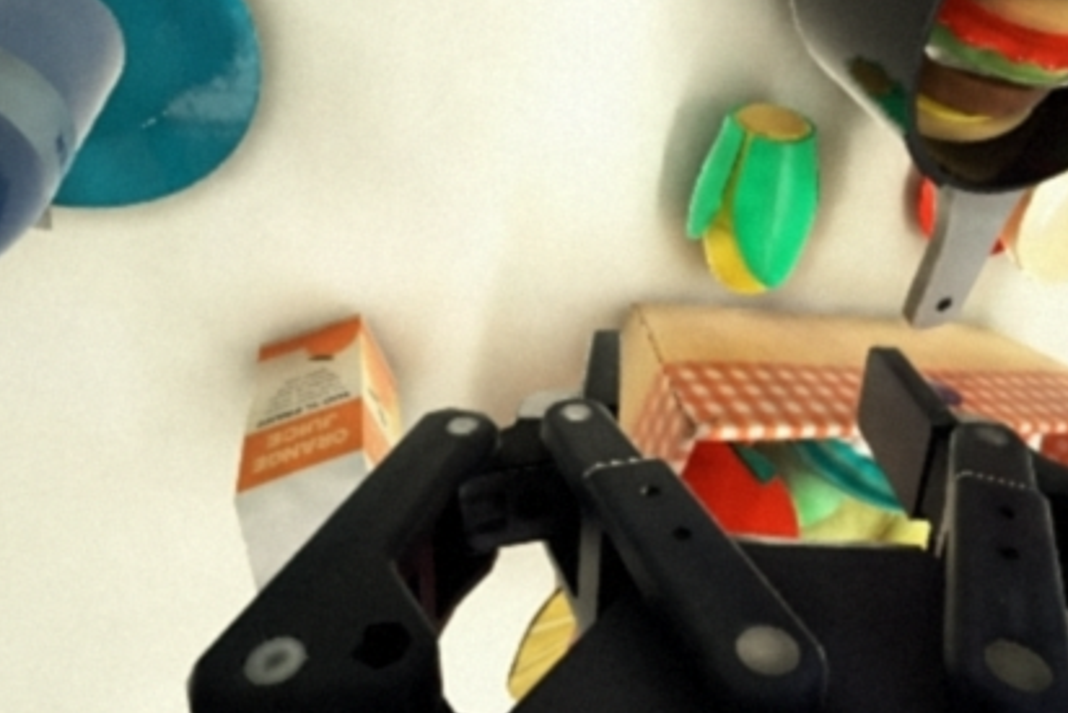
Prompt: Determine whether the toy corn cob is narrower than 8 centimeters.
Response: yep

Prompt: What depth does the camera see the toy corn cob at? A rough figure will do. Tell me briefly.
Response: About 25 centimeters from the camera.

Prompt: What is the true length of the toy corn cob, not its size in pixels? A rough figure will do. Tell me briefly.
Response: around 7 centimeters

